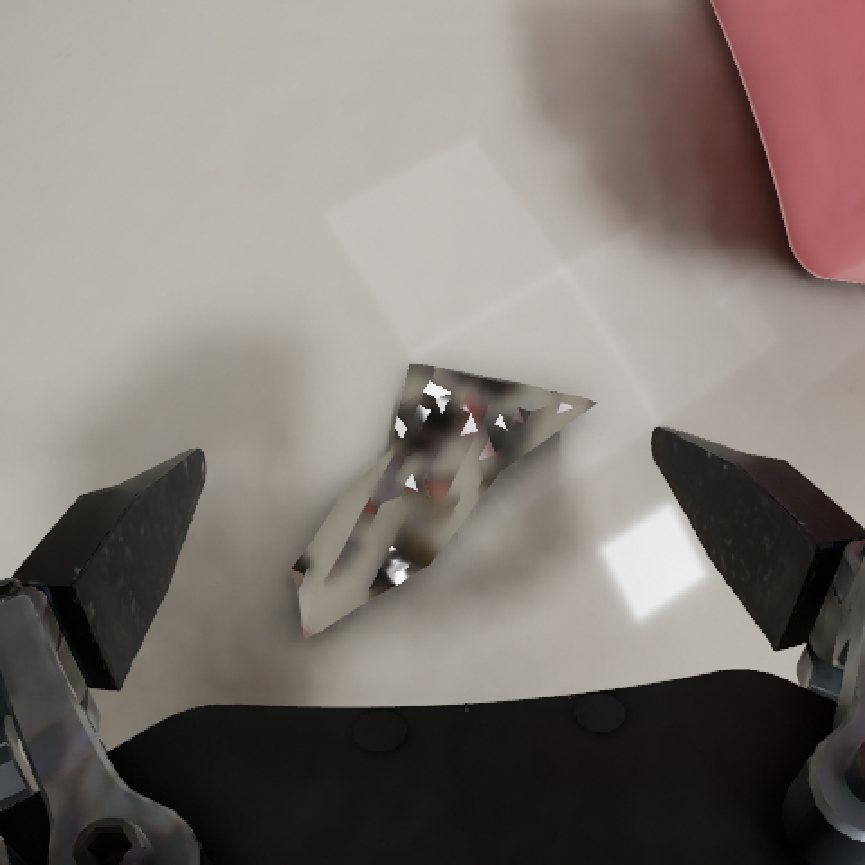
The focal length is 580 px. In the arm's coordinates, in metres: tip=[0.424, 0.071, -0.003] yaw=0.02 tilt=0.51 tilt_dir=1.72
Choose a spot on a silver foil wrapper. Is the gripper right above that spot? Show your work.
Silver foil wrapper: pixel (417, 500)
Spot straight below the gripper: (430, 436)
Gap right in the image: about -0.004 m
Gap up in the image: about -0.017 m
Image right, in the arm's axes = (cos(yaw), sin(yaw)) = (cos(0.02), sin(0.02)) = (1.000, 0.020)
Image up, in the arm's axes = (-sin(yaw), cos(yaw)) = (-0.020, 1.000)
Move = gap right * image right + gap up * image up = -0.004 * (1.000, 0.020) + (-0.017) * (-0.020, 1.000) = (-0.004, -0.017) m
Goal = tip + move = (0.424, 0.071) + (-0.004, -0.017) = (0.420, 0.054) m
Length of the move = sqrt((-0.004)^2 + (-0.017)^2) = 0.017 m
Lined up (within 0.02 m)? 0.017 < 0.02, so yes
